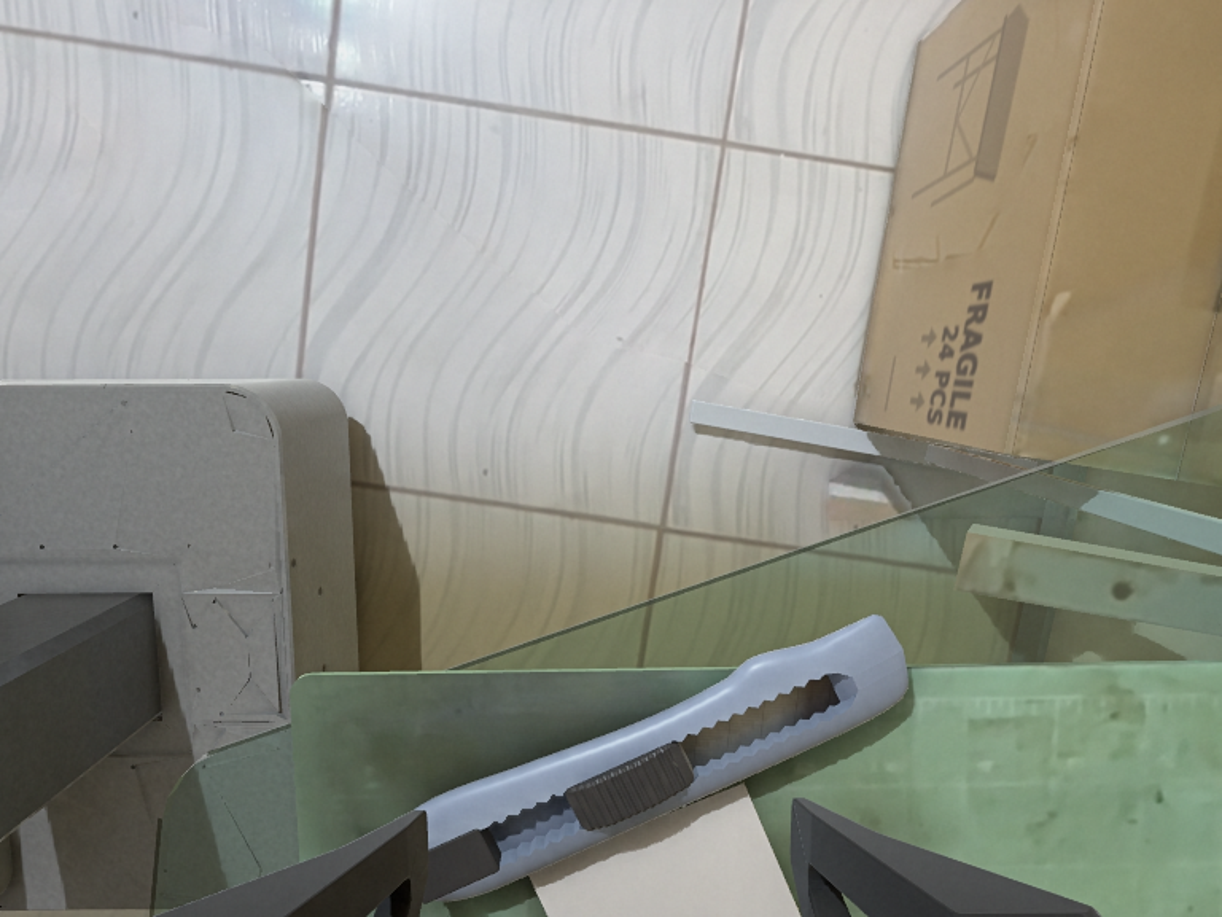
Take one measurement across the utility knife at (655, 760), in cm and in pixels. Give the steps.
True size ≈ 2.6 cm
Edges: (638, 721), (676, 808)
Size in the image = sqrt((676 - 638)^2 + (808 - 721)^2) = 95 px
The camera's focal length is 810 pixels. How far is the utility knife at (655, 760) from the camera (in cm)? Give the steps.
Distance = focal length * true size / size in the image = 810 * 2.6 / 95 = 22.2 cm
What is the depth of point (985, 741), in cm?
22.6
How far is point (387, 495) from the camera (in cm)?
96.5
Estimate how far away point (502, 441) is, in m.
0.958
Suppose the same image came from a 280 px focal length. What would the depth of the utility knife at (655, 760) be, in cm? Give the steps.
Distance = focal length * true size / size in the image = 280 * 2.6 / 95 = 7.7 cm
